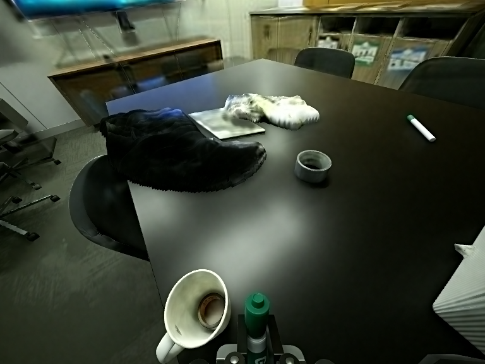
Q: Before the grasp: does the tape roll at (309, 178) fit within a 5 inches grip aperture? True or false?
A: True.
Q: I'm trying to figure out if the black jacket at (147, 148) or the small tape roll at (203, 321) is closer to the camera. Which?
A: small tape roll
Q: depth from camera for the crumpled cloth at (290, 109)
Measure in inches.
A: 26.2
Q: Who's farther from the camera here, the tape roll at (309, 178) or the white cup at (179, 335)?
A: tape roll
